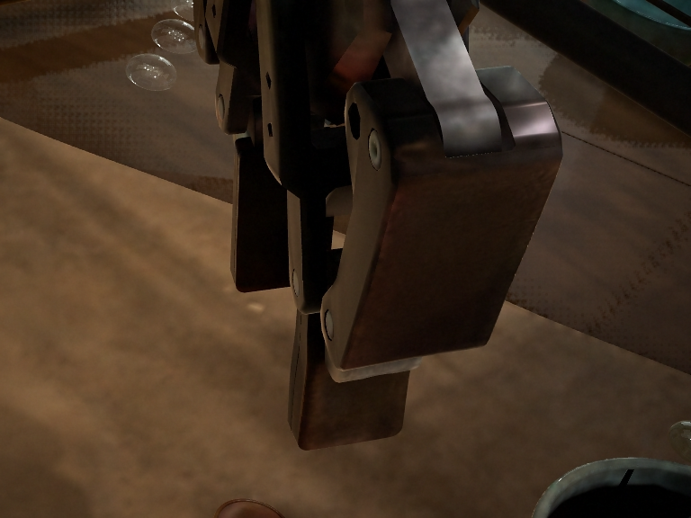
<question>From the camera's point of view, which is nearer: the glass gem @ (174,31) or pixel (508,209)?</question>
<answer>Pixel (508,209)</answer>
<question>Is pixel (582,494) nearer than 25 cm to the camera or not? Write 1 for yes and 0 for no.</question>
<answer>0</answer>
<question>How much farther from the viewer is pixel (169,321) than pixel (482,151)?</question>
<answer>Approximately 25 cm</answer>
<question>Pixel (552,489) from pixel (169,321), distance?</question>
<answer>Approximately 18 cm</answer>
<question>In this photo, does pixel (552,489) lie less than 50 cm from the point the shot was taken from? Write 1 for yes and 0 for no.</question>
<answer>1</answer>
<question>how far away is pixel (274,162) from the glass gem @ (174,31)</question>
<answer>Approximately 36 cm</answer>
